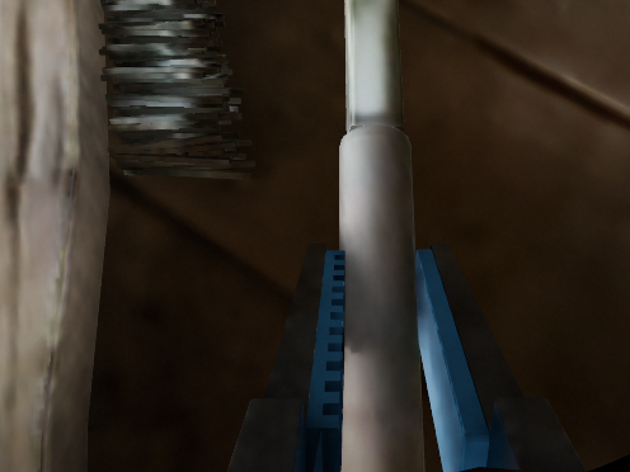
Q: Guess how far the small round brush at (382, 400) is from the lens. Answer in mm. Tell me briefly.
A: 94 mm from the camera.
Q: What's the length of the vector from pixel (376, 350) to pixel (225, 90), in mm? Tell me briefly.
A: Around 102 mm.
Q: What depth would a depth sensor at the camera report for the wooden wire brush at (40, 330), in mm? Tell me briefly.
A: About 136 mm from the camera.
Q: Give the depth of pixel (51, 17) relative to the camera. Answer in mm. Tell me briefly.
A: Maybe 156 mm.
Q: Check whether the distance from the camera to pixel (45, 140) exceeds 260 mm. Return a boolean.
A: False
